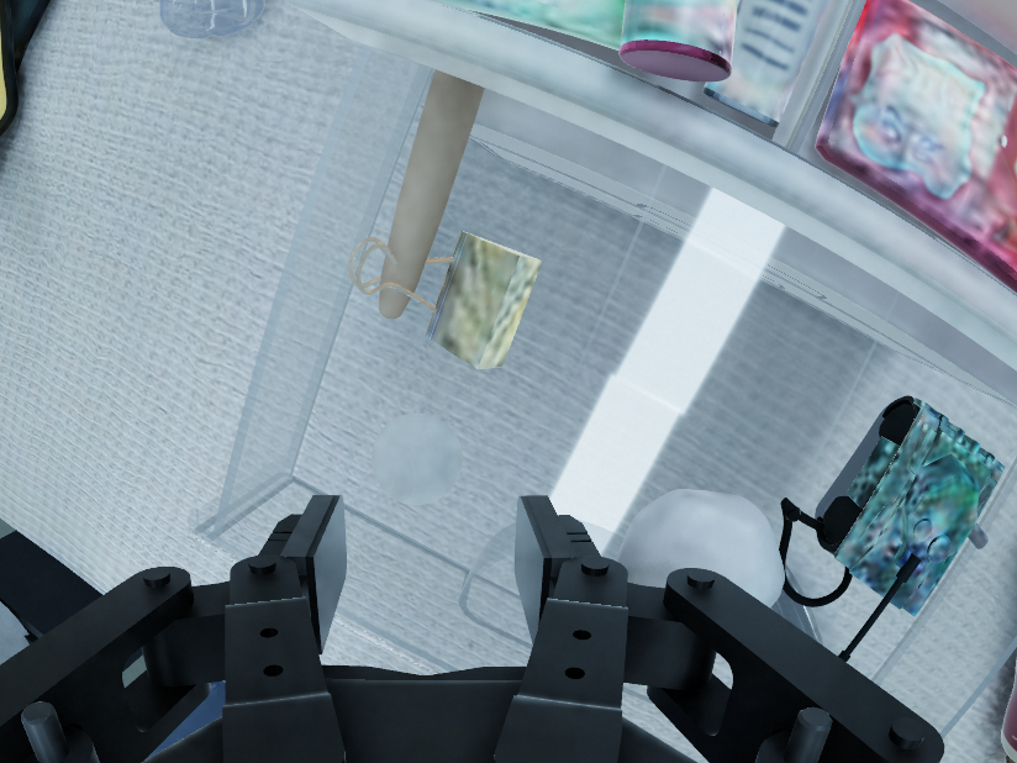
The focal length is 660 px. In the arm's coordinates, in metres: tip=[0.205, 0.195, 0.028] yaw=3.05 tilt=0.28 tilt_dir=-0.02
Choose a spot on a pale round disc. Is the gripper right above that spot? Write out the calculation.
Pale round disc: pixel (431, 468)
Where the gripper would land: (469, 484)
Error right in the picture ≈ -0.005 m
Error up in the picture ≈ 0.012 m
Picture right, in the arm's axes = (cos(yaw), sin(yaw)) = (cos(3.05), sin(3.05)) = (-0.996, 0.091)
Picture up, in the arm's axes = (-sin(yaw), cos(yaw)) = (-0.091, -0.996)
Move = error right * picture right + error up * picture up = -0.005 * (-0.996, 0.091) + 0.012 * (-0.091, -0.996) = (0.004, -0.012) m
Goal = tip + move = (0.205, 0.195) + (0.004, -0.012) = (0.209, 0.183) m
Length of the move = sqrt(0.004^2 + (-0.012)^2) = 0.013 m
Lined up (within 0.02 m)? 0.013 < 0.02, so yes
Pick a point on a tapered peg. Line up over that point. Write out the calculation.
Tapered peg: pixel (442, 163)
Where the gripper would land: (469, 484)
Error right in the picture ≈ -0.002 m
Error up in the picture ≈ 0.087 m
Picture right, in the arm's axes = (cos(yaw), sin(yaw)) = (cos(3.05), sin(3.05)) = (-0.996, 0.091)
Picture up, in the arm's axes = (-sin(yaw), cos(yaw)) = (-0.091, -0.996)
Move = error right * picture right + error up * picture up = -0.002 * (-0.996, 0.091) + 0.087 * (-0.091, -0.996) = (-0.006, -0.087) m
Goal = tip + move = (0.205, 0.195) + (-0.006, -0.087) = (0.199, 0.108) m
Length of the move = sqrt((-0.006)^2 + (-0.087)^2) = 0.087 m
Already lined up (within 0.02 m)? 0.087 >= 0.02, so no
